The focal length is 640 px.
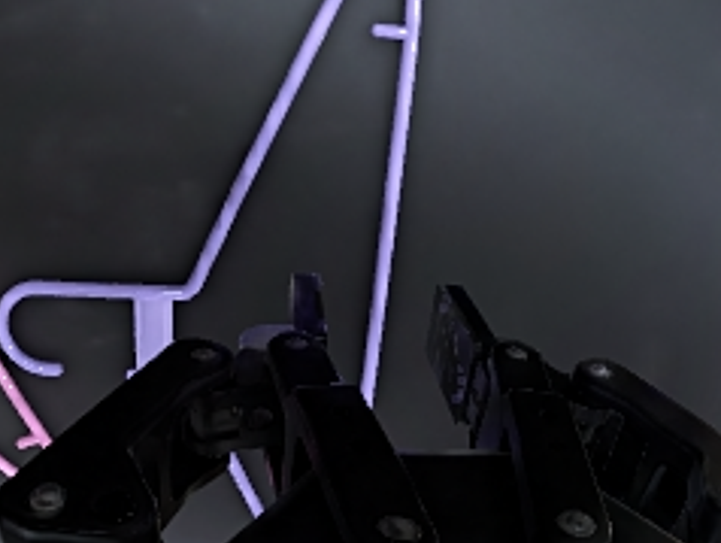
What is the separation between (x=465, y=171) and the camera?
307 millimetres

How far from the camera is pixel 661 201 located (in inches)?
12.98

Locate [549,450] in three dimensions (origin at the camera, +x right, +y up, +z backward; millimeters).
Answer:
(31, -28, -97)

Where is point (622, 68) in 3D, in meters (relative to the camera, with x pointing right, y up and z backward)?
(0.136, 0.104, -0.299)

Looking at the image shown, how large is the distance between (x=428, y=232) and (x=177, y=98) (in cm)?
13.7

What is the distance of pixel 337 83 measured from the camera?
0.283 metres

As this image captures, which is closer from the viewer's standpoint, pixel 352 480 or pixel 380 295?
pixel 352 480

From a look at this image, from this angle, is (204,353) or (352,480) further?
(204,353)

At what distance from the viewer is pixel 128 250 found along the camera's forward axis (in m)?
0.296

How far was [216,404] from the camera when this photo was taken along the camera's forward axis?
0.119 m

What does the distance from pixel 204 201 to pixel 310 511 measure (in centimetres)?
22.8

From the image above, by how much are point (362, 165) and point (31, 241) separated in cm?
16.7

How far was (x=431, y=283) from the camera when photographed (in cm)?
32.6

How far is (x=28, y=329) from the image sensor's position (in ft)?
0.992

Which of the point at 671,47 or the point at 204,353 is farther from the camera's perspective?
the point at 671,47

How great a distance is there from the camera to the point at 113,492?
0.265 feet

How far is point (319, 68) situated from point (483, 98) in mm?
79

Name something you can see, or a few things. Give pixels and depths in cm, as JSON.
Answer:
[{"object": "light purple coat hanger", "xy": [159, 326], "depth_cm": 30.6}]
